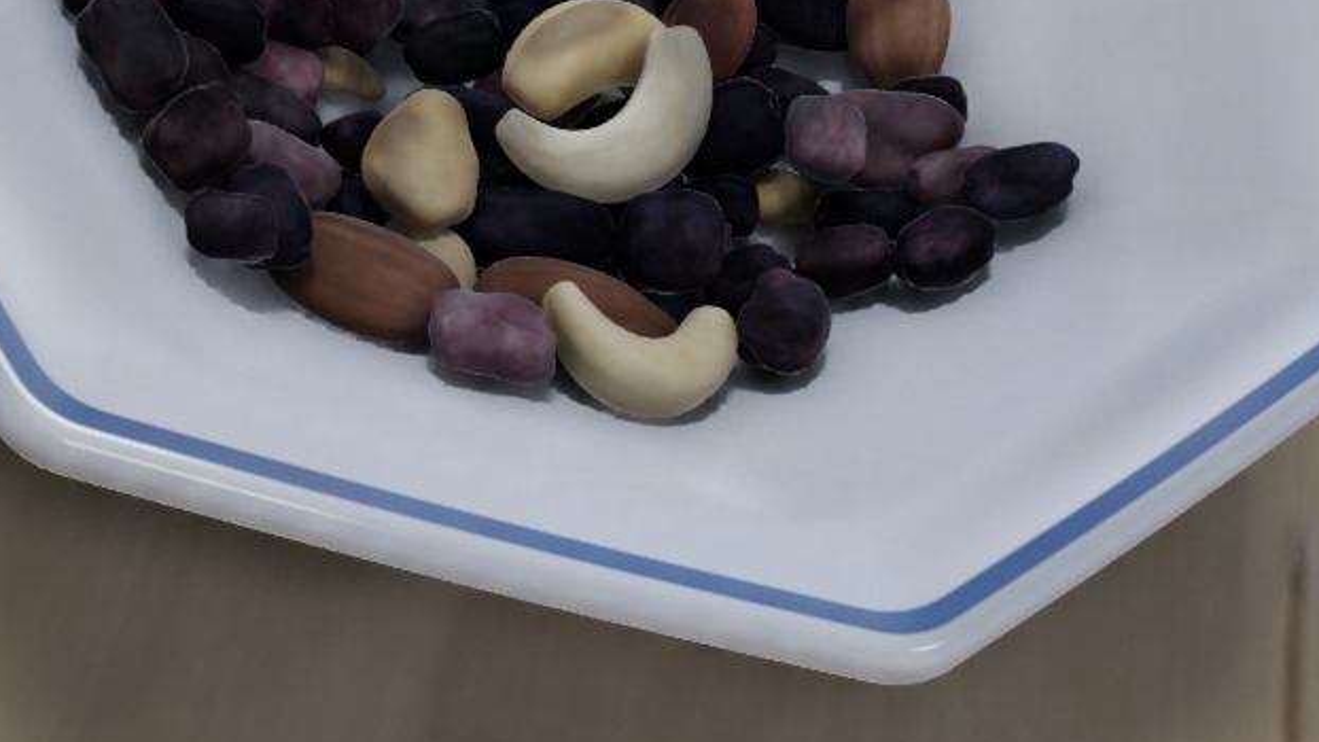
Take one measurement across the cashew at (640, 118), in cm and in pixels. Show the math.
Physical size ≈ 2.1 cm
Edge pixels: (532, 178), (712, 79)
Size in the image = sqrt((712 - 532)^2 + (178 - 79)^2) = 205 px
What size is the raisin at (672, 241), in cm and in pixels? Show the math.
Physical size ≈ 1.1 cm
Edge pixels: (619, 241), (724, 241)
Size in the image = 724 - 619 = 105 px
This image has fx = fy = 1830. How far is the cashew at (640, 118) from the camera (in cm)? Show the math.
Depth = focal length * physical size / size in the image = 1830 * 2.1 / 205 = 18.7 cm
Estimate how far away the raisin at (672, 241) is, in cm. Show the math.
Depth = focal length * physical size / size in the image = 1830 * 1.1 / 105 = 19.2 cm
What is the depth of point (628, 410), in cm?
17.7
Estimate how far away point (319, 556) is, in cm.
18.5
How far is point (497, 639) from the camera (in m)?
0.184
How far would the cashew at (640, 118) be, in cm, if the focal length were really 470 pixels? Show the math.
Depth = focal length * physical size / size in the image = 470 * 2.1 / 205 = 4.8 cm
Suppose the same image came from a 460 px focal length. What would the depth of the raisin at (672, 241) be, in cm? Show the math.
Depth = focal length * physical size / size in the image = 460 * 1.1 / 105 = 4.8 cm
